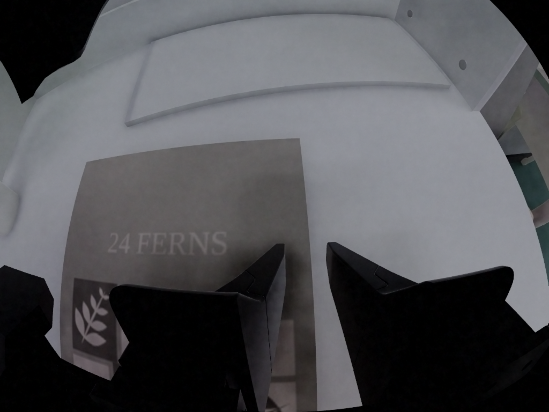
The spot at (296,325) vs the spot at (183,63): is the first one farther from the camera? Nope
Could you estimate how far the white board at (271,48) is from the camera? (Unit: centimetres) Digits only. 24.3
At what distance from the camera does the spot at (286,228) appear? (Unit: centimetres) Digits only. 13.1
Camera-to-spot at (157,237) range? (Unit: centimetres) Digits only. 13.1
